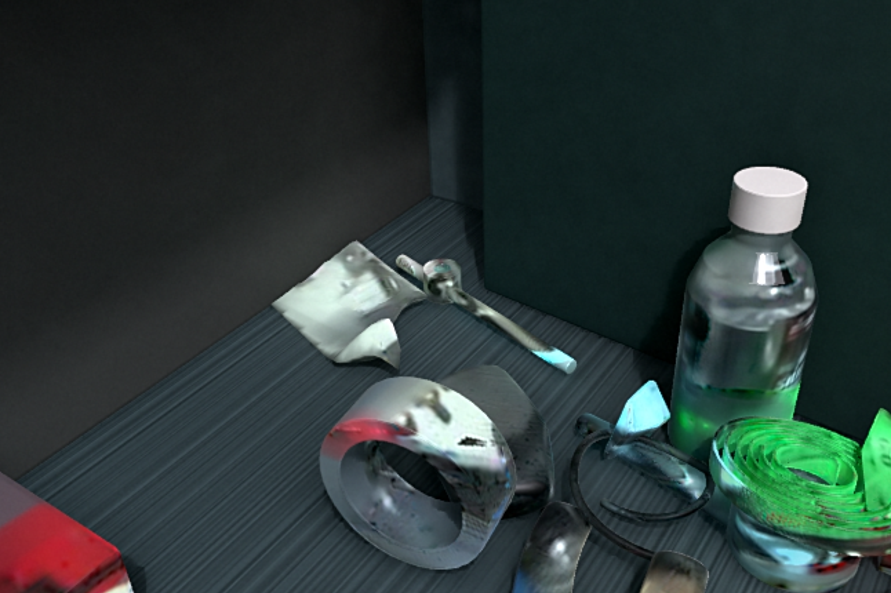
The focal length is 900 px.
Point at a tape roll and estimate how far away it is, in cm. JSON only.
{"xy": [457, 450], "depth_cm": 31.6}
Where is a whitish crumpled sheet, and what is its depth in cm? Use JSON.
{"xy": [362, 294], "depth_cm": 52.2}
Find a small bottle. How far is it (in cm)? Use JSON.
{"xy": [759, 328], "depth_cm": 34.2}
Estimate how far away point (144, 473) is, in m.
0.41
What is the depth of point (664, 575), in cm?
31.4
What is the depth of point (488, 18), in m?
0.44
